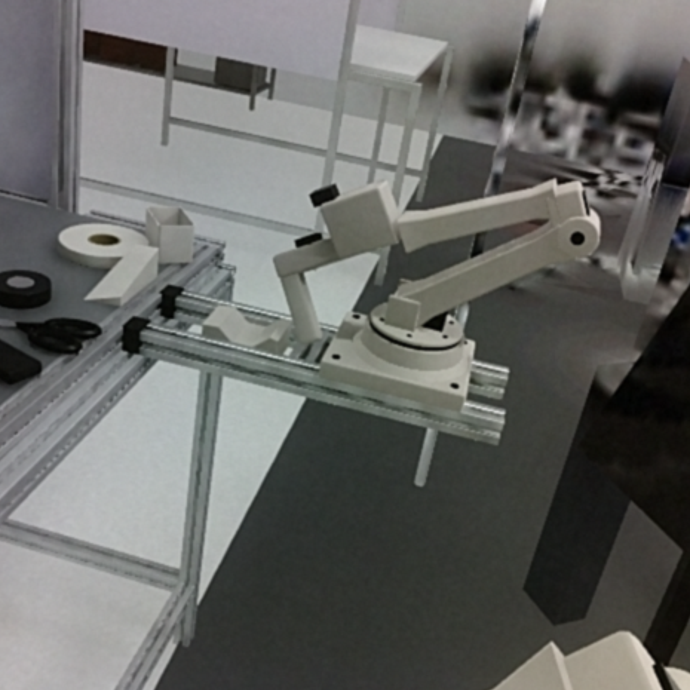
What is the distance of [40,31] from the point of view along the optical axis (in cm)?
117.1

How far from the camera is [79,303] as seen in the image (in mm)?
976

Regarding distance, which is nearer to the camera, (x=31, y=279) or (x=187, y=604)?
(x=31, y=279)

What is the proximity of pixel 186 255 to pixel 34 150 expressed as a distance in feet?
1.061

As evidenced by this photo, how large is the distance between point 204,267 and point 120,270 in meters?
0.177

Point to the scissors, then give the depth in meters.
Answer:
(37, 330), 0.888 meters

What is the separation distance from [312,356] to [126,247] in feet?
1.043

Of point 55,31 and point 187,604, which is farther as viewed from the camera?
point 187,604

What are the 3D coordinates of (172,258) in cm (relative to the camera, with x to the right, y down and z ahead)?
(-22.6, -11.3, 111.7)

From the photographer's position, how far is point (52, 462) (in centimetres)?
79.2

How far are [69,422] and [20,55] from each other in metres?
0.637

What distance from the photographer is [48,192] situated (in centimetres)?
127.3

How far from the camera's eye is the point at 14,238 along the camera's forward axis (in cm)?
111.0

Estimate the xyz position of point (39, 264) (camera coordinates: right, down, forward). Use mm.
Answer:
(-378, -99, 1050)

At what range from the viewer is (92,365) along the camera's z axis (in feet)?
2.943

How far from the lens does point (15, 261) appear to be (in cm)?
104.7

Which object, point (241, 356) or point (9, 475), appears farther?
point (241, 356)

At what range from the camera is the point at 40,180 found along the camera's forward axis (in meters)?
1.267

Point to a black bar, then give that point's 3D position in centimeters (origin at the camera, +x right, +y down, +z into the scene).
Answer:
(9, 361), at (-32.1, 1.6, 81.5)

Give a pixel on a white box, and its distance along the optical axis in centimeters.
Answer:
(163, 227), 109.1 centimeters
